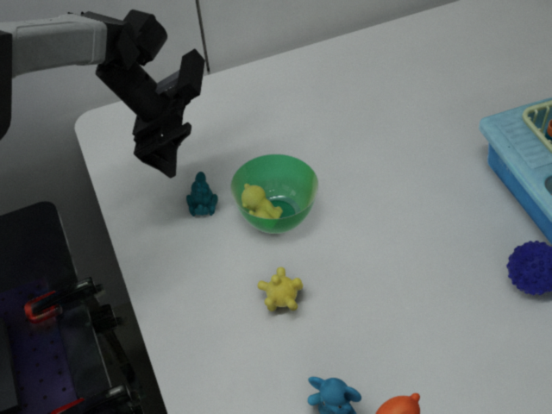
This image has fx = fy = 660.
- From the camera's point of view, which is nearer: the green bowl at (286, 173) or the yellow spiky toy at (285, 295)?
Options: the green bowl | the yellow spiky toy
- the yellow spiky toy
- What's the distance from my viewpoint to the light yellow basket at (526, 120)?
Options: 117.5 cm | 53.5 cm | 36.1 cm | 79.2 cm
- 117.5 cm
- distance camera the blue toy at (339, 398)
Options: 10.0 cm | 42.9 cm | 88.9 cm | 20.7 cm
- 88.9 cm
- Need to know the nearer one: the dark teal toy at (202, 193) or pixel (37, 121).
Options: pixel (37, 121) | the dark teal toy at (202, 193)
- the dark teal toy at (202, 193)
